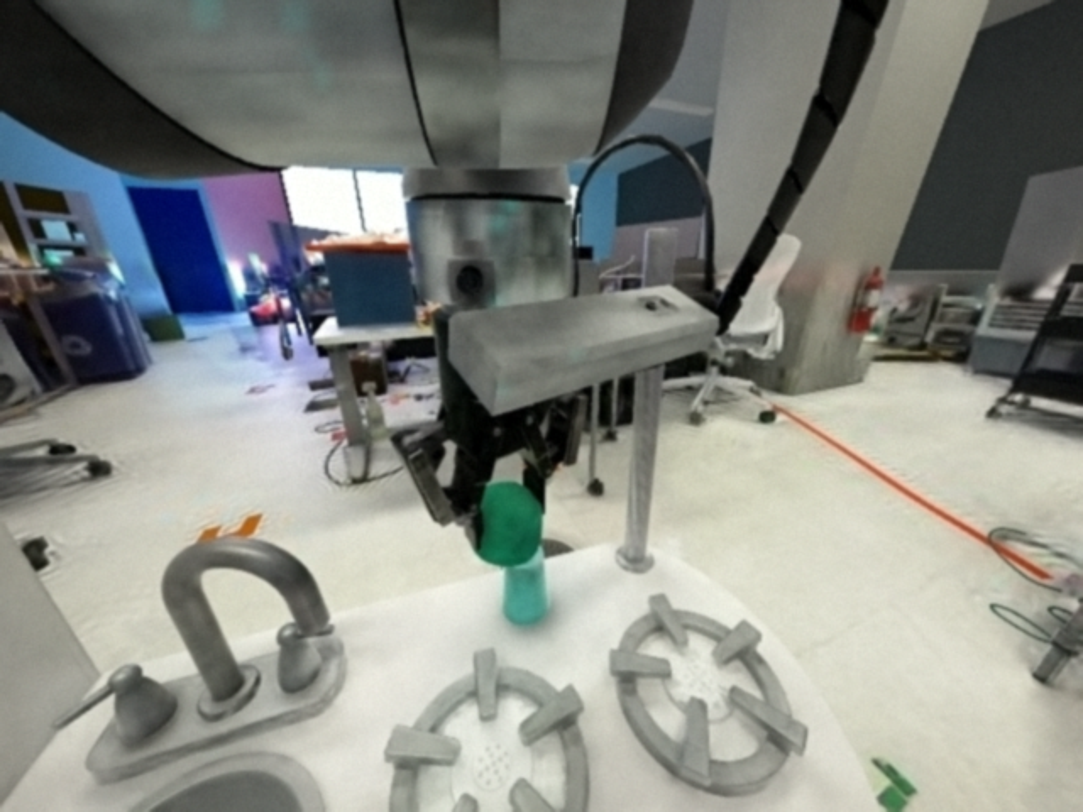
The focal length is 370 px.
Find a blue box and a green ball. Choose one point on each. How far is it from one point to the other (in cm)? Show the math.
Blue box: at (362, 295), depth ≈ 129.3 cm
Green ball: at (508, 537), depth ≈ 26.0 cm
Difference in the image plane ≈ 77.8 cm
Depth difference = 129.3 - 26.0 = 103.3 cm
Straight-line distance = sqrt(difference in the image plane^2 + depth difference^2) = sqrt(77.8^2 + 103.3^2) = 129.3 cm
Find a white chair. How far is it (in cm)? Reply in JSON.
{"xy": [752, 315], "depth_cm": 184.3}
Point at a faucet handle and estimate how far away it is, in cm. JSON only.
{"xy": [136, 692], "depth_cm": 25.8}
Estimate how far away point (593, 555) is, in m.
0.442
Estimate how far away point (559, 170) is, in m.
0.169
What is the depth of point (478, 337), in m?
0.125
